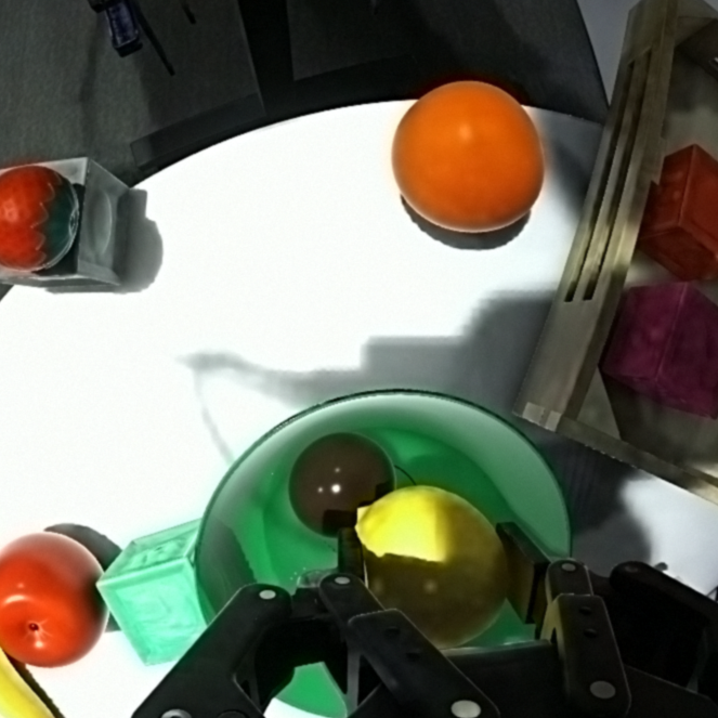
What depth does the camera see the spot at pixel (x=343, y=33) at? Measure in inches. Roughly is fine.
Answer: 37 in
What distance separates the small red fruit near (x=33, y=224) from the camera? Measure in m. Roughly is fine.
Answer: 0.15 m
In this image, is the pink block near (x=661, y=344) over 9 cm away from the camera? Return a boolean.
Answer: true
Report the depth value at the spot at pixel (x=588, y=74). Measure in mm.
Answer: 998 mm
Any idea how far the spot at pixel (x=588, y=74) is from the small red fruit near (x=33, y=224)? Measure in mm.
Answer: 1295 mm
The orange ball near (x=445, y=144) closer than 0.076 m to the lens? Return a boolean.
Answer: false
